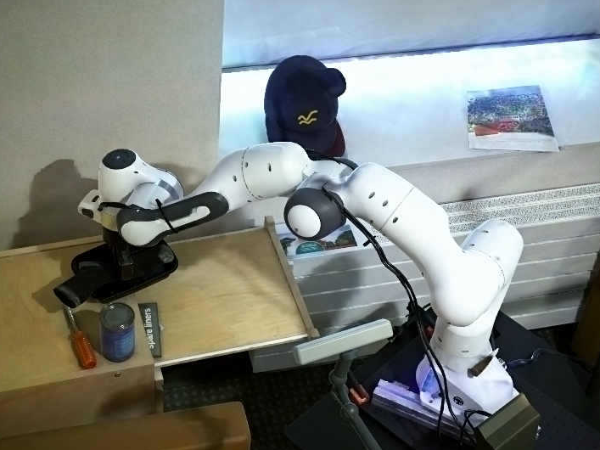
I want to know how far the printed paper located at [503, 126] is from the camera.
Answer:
3.26 m.
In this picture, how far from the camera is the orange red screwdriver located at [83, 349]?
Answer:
2.69 m.
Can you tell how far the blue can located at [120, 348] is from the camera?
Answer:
2.67 m.
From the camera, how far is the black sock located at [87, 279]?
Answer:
2.74 m.
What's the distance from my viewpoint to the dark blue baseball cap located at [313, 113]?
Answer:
3.06 m.
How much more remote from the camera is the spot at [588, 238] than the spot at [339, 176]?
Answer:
0.92 m.
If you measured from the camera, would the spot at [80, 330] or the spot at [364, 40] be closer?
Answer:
The spot at [80, 330].
